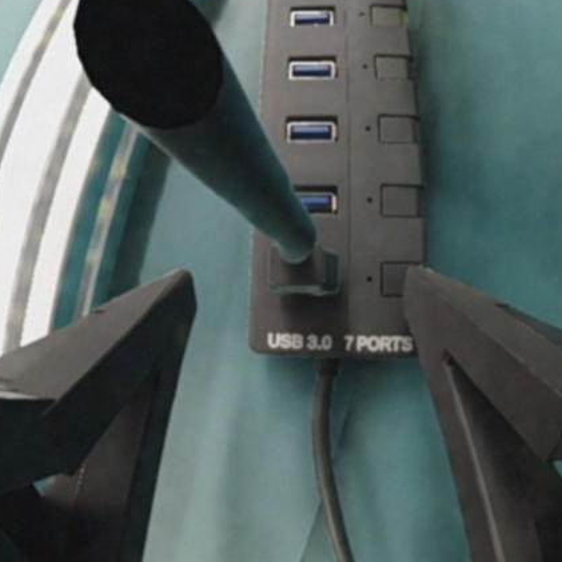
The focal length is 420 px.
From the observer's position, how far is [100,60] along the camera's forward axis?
1.5 centimetres

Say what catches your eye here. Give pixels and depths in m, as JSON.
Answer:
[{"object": "black usb cable", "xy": [199, 94], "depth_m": 0.023}]

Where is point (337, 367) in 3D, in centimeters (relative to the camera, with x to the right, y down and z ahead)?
(1.6, 2.5, 11.5)

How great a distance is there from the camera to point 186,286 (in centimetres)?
9.2

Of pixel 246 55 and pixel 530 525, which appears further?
pixel 246 55

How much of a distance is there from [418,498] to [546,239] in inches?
3.75

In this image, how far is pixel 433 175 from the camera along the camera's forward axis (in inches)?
4.96

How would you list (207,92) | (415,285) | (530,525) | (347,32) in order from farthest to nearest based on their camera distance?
(347,32) > (415,285) > (530,525) > (207,92)

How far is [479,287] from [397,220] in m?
0.040

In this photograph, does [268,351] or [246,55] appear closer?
[268,351]

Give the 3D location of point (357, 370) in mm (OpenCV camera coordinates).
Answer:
(23, 28, 125)

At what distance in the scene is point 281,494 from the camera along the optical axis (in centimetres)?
12.5

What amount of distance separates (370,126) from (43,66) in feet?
0.378

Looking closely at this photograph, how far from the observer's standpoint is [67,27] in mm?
117

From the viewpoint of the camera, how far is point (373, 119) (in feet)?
0.359

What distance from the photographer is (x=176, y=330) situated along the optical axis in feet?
0.280

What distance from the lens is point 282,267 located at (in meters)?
0.071

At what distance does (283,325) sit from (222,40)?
0.110 meters
